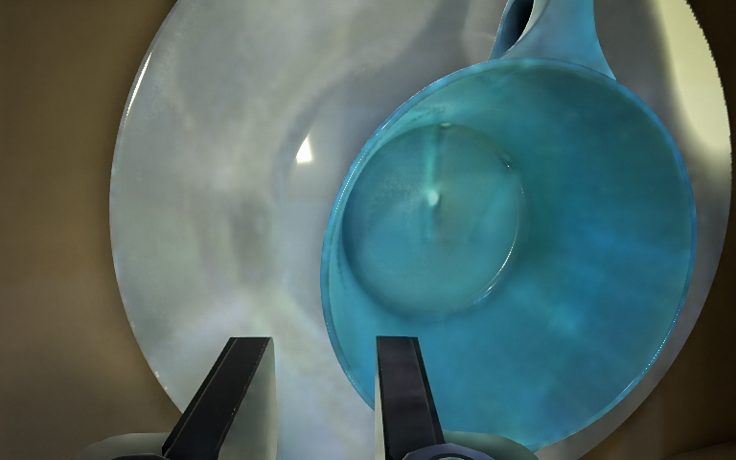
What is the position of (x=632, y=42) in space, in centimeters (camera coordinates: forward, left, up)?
(18.9, -9.0, 6.3)

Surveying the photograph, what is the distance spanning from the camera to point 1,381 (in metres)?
0.181

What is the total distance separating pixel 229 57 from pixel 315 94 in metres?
0.030

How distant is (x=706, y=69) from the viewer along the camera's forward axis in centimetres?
19.2

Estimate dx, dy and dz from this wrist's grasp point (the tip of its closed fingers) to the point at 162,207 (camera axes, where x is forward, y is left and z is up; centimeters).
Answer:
(6.3, 5.2, 3.5)

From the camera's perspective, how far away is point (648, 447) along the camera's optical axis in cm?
25.1

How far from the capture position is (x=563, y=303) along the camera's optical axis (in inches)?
6.89

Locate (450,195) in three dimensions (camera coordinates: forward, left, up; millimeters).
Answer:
(189, -28, 12)

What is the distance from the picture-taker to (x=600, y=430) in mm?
212

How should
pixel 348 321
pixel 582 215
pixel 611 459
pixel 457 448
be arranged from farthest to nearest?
pixel 611 459 > pixel 582 215 > pixel 348 321 > pixel 457 448

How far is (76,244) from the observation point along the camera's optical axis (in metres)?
0.179

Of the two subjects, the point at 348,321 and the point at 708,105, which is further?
the point at 708,105

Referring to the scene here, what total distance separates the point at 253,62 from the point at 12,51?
0.235ft

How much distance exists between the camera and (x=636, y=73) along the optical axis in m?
0.193

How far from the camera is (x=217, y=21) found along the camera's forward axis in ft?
0.506

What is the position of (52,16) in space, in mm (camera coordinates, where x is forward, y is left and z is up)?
(165, 94, 63)

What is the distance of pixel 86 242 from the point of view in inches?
7.06

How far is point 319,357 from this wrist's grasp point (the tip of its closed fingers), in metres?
0.097

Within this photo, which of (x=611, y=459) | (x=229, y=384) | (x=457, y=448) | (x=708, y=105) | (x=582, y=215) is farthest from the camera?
(x=611, y=459)

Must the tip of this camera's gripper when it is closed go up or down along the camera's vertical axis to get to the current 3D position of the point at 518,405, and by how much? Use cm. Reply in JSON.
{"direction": "down", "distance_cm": 2.1}

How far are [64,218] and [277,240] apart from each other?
0.067 metres

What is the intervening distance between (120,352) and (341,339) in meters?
0.099

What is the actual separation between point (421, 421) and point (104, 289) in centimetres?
14.9

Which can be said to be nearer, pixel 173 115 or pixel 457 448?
pixel 457 448

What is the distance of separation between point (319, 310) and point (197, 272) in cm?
4.5

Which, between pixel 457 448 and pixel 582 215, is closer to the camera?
pixel 457 448

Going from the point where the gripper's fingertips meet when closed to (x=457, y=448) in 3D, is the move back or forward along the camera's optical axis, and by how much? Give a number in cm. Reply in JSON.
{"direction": "back", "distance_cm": 4.2}
